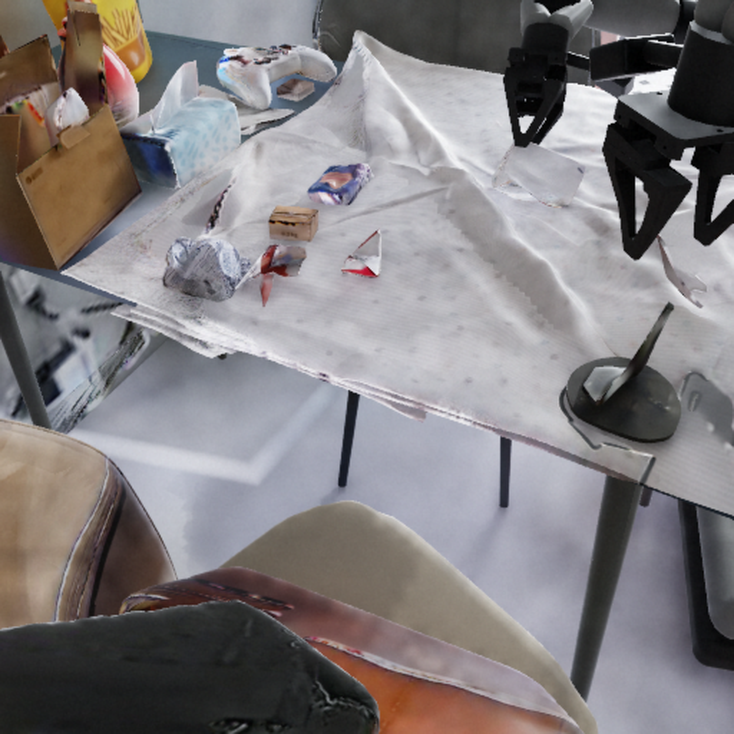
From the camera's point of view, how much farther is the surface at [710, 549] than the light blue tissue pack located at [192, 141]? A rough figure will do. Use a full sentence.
The surface at [710, 549] sits deeper in the scene than the light blue tissue pack located at [192, 141], by 26 cm.
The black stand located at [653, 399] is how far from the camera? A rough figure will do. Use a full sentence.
From the viewpoint of this photo, the black stand located at [653, 399] is 62 cm away.
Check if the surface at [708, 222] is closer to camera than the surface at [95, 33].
yep
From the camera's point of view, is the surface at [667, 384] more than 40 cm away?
yep
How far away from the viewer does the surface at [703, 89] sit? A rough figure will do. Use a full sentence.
The camera sees the surface at [703, 89] at a depth of 44 cm.
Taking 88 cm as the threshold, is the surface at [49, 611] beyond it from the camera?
nope
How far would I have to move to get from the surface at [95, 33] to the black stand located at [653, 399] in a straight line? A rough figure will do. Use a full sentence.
The actual distance between the surface at [95, 33] and the black stand located at [653, 399] is close to 68 cm.
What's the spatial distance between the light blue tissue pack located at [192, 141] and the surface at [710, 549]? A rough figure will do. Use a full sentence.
The light blue tissue pack located at [192, 141] and the surface at [710, 549] are 95 cm apart.
